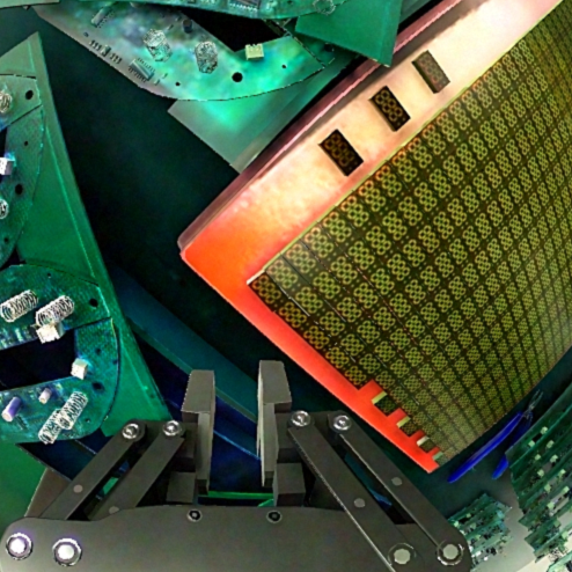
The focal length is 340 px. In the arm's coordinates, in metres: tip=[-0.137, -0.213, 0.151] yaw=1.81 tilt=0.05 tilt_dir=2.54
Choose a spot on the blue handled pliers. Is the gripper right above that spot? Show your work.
Blue handled pliers: at (525, 423)
Where the gripper would land: (233, 305)
Offset right in the picture ≈ 0.310 m
Offset up in the picture ≈ -0.163 m
Picture right, in the arm's axes = (cos(yaw), sin(yaw)) = (cos(1.81), sin(1.81)) = (-0.237, 0.972)
Picture up, in the arm's axes = (-sin(yaw), cos(yaw)) = (-0.972, -0.237)
Move = offset right × picture right + offset up × picture up = 0.310 × (-0.237, 0.972) + (-0.163) × (-0.972, -0.237) = (0.085, 0.340) m
Target = tip + move = (-0.137, -0.213) + (0.085, 0.340) = (-0.052, 0.127) m
Length of the move = √(0.085² + 0.340²) = 0.350 m
Lined up (within 0.02 m)? 0.350 ≥ 0.02, so no
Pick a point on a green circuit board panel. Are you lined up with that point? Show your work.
Green circuit board panel: at (29, 314)
Where the gripper would land: (233, 305)
Offset right in the picture ≈ -0.096 m
Offset up in the picture ≈ 0.008 m (as if seen from straight overhead; perspective puts the point's pixel below the landing spot)
Picture right, in the arm's axes = (cos(yaw), sin(yaw)) = (cos(1.81), sin(1.81)) = (-0.237, 0.972)
Picture up, in the arm's axes = (-sin(yaw), cos(yaw)) = (-0.972, -0.237)
Move = offset right × picture right + offset up × picture up = -0.096 × (-0.237, 0.972) + 0.008 × (-0.972, -0.237) = (0.015, -0.095) m
Target = tip + move = (-0.137, -0.213) + (0.015, -0.095) = (-0.122, -0.308) m
Length of the move = √(0.015² + (-0.095)²) = 0.096 m
Lined up (within 0.02 m)? 0.096 ≥ 0.02, so no
